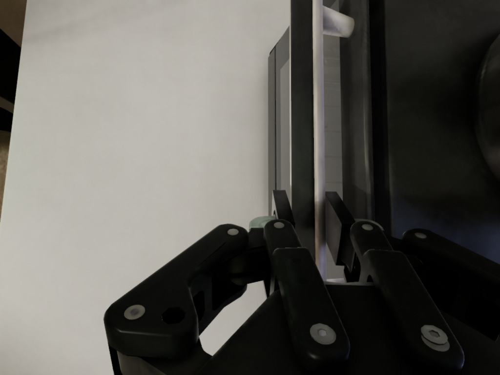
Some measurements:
> What's the sideways correction so the jaws line up with pixel [13, 281], in inches? Use a full sentence.
The side offset from the fingertips to pixel [13, 281] works out to 10.6 in to the left.
> Okay so which is closer to the fingers, pixel [204, 14] or pixel [221, 88]? Use a full sentence.
Looking at pixel [204, 14] and pixel [221, 88], the one closer to the robot's fingers is pixel [221, 88].
> Forward distance along the approach axis, fingertips to pixel [13, 281], in inches? Use a full sentence.
Only counting the approach direction, pixel [13, 281] is forward of the fingertip plane by 4.1 in.
